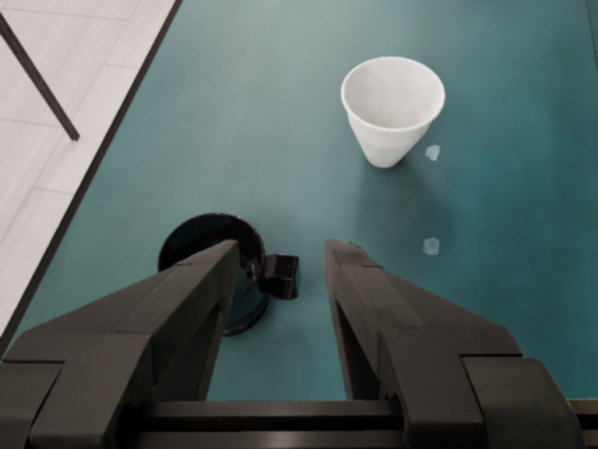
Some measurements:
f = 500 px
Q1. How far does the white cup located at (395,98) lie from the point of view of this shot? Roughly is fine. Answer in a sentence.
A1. From the lens, the white cup located at (395,98) is about 43 cm away.

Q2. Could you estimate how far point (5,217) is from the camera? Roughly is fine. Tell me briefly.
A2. The photo places point (5,217) at a depth of 134 cm.

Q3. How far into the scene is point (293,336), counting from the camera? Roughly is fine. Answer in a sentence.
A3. From the look of it, point (293,336) is 37 cm from the camera.

